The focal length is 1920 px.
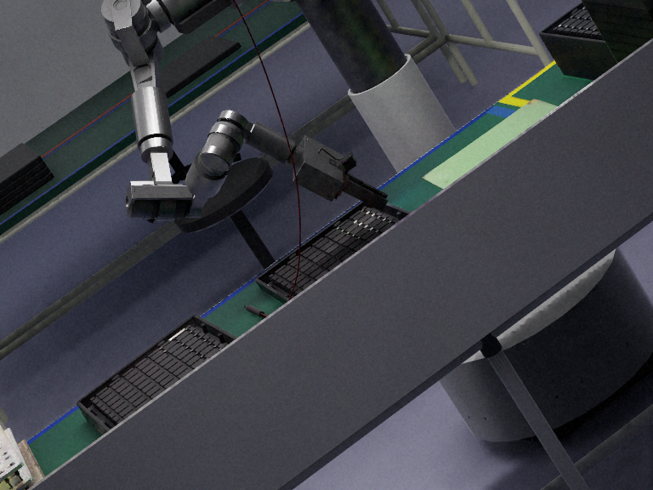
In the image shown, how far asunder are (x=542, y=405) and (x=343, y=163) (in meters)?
0.864

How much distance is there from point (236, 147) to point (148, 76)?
0.497 meters

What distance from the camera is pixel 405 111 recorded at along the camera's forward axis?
13.456ft

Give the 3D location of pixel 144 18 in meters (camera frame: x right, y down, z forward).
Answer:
(-0.371, -0.463, 3.922)

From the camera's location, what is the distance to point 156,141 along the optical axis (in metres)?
3.864

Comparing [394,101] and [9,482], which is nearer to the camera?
[9,482]

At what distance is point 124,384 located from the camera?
11.975 feet

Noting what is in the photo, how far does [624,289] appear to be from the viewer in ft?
13.784

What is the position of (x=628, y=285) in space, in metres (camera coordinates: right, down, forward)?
(0.666, 0.089, 4.224)

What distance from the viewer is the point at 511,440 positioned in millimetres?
4236

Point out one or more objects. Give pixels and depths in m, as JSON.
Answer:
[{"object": "tray", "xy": [593, 54], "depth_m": 3.660}]

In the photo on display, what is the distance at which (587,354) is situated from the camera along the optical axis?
4128 mm

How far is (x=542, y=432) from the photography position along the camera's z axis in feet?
10.353

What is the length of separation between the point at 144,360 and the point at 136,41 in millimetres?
673

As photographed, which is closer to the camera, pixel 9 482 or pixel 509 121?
pixel 9 482

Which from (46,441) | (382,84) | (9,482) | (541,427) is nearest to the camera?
(541,427)

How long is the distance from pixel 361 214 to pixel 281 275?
20.3cm

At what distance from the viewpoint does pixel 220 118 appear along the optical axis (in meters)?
3.568
